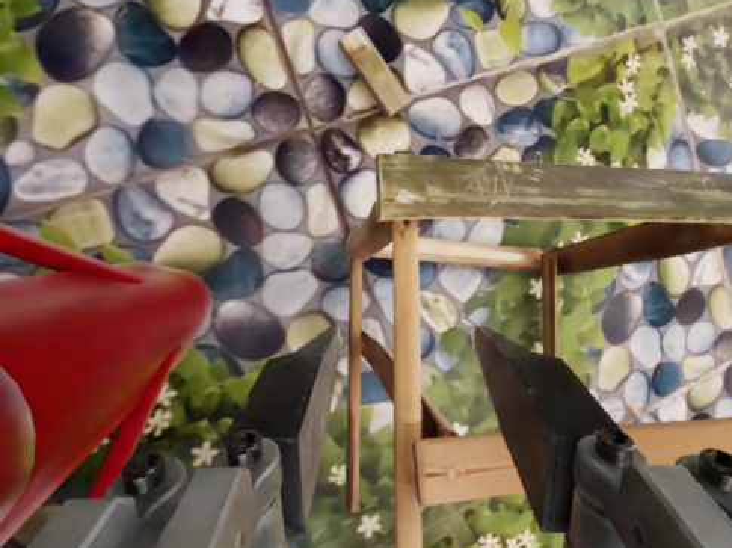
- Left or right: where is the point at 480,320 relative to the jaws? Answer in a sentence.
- The side of the gripper that the point at 480,320 is on is the right.
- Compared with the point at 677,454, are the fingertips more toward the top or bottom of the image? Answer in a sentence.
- The fingertips are nearer the top of the image than the point at 677,454.
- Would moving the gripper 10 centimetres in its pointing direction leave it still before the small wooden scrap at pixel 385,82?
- Yes
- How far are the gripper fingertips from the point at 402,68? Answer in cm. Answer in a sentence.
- The point at 402,68 is located 32.2 centimetres from the end effector's fingertips.
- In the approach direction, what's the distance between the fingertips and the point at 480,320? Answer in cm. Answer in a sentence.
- The remaining forward travel before the fingers are even with the point at 480,320 is 26.3 centimetres.
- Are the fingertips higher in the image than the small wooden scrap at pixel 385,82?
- No.
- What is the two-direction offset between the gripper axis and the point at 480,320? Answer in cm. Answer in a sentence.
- The sideways and vertical offset from the gripper's axis to the point at 480,320 is 8.8 centimetres to the right and 11.2 centimetres down.
